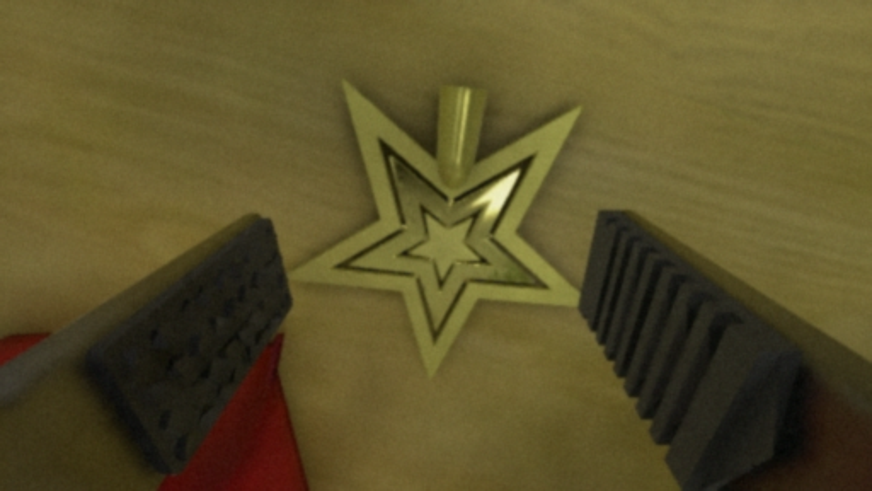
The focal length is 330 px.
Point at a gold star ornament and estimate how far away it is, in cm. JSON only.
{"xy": [458, 125], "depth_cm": 12.7}
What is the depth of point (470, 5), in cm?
13.0
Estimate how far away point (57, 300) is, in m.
0.178
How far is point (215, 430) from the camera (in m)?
0.131
